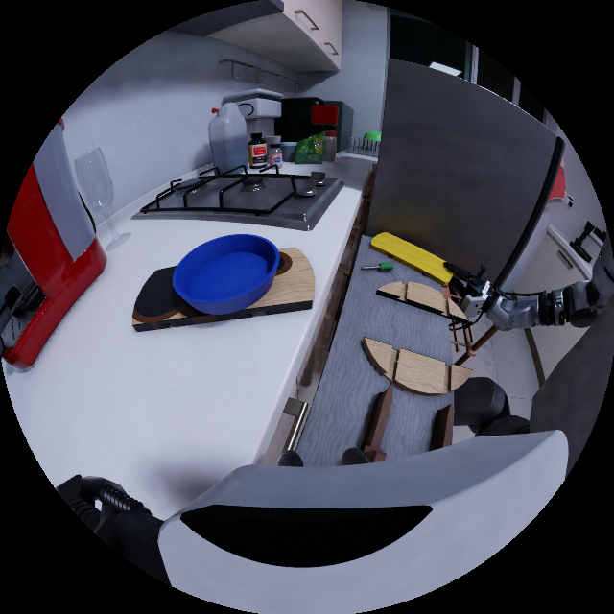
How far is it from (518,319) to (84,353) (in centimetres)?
67.3

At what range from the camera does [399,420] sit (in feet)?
0.696

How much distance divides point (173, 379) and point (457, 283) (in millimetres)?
509

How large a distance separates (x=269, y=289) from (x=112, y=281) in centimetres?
25.7

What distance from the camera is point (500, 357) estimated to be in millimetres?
1030

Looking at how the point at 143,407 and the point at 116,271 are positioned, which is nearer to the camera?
the point at 143,407

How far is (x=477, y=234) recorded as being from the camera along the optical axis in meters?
0.386

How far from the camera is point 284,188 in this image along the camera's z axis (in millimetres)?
432

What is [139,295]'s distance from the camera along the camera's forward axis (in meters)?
0.188

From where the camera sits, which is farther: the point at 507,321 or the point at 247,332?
the point at 507,321

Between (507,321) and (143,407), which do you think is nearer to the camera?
(143,407)

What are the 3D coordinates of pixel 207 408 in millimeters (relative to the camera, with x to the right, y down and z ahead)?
(-71, 72, 130)

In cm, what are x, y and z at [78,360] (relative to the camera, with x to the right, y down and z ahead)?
(-26.0, 6.0, 13.7)

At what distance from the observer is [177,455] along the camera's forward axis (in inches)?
4.06

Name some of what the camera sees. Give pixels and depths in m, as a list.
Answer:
- dish (251, 270): 0.207 m
- batten (372, 445): 0.175 m
- scorched plank (157, 290): 0.193 m
- large translucent container (225, 150): 0.474 m
- clear champagne glass (97, 200): 0.210 m

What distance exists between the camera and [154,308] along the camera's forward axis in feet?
0.578

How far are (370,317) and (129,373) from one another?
317mm

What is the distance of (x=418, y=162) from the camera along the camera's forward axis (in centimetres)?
33.5
